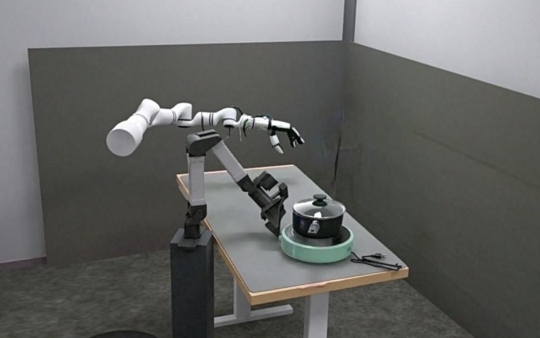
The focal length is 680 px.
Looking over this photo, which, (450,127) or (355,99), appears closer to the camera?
(450,127)

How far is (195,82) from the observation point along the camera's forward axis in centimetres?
405.2

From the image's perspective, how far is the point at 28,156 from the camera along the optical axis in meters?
3.891

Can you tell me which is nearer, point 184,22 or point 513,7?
point 513,7

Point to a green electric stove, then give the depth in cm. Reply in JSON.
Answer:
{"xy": [296, 248], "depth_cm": 245.4}

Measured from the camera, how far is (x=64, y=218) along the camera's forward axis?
13.143ft

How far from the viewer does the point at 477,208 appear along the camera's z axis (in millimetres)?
3286

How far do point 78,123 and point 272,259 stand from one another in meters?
1.847

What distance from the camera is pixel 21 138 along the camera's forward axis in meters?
3.846

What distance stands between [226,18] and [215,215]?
163.1 centimetres

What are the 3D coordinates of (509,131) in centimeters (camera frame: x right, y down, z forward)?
(108.0, -17.0, 302.2)

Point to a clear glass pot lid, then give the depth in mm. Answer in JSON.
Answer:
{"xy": [320, 207], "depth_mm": 2500}

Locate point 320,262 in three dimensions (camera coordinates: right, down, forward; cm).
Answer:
(18.1, 33.7, 244.0)

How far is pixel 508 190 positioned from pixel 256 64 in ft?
5.795

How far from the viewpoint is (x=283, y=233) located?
2.538 meters

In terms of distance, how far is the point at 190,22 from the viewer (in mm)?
4002

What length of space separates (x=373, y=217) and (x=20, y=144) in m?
2.114

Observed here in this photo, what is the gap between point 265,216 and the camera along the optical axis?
101.77 inches
